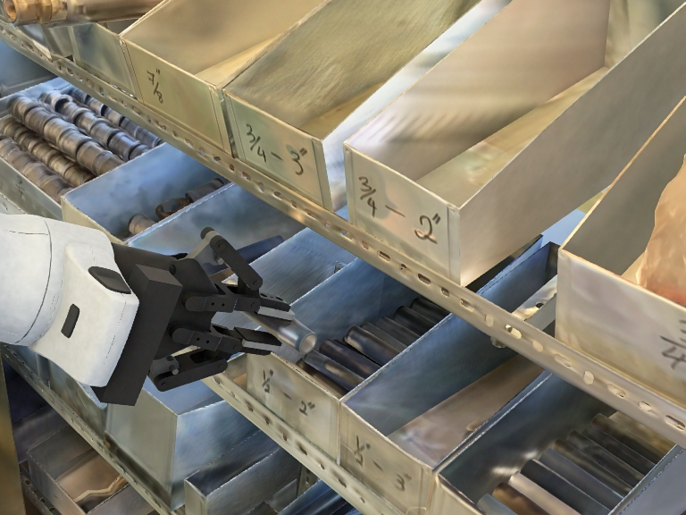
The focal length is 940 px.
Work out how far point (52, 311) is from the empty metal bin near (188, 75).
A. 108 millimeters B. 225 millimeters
B
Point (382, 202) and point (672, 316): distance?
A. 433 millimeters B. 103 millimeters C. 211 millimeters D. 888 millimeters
C
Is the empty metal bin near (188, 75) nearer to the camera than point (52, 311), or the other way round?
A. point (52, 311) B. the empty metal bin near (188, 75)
A
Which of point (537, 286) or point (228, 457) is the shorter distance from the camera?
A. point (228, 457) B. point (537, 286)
B
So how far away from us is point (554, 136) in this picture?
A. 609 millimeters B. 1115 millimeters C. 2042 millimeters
A
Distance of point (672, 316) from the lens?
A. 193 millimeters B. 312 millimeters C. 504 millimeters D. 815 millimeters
C
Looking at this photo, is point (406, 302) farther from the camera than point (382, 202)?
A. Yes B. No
A
